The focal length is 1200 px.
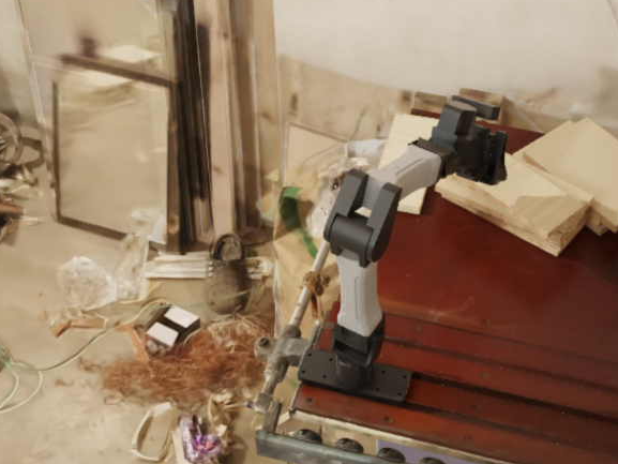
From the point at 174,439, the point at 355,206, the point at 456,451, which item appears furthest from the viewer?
the point at 174,439

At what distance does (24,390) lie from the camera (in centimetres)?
337.7

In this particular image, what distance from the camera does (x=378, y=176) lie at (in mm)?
1919

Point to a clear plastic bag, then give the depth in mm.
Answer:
[92,288], 3596 mm

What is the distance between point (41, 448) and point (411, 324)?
54.33 inches

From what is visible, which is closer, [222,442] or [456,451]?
[456,451]

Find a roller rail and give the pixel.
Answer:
[342, 457]

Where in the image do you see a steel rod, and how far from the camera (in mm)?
[305,299], 2407 mm

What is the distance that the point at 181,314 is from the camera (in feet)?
11.393

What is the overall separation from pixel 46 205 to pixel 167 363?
80.3 centimetres

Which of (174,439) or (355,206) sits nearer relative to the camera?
(355,206)

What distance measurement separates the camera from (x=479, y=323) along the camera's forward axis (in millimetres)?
2291

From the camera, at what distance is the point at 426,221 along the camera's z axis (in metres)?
2.477

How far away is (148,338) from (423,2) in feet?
4.028

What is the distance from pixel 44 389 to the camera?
3379mm

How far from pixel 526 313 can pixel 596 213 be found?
0.889ft

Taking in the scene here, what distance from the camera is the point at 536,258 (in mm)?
2400

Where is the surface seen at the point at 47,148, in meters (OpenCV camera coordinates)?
(-0.789, -0.252, 3.624)

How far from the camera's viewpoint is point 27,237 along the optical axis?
3.796 metres

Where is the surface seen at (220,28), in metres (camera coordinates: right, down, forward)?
(-0.238, -0.546, 3.221)
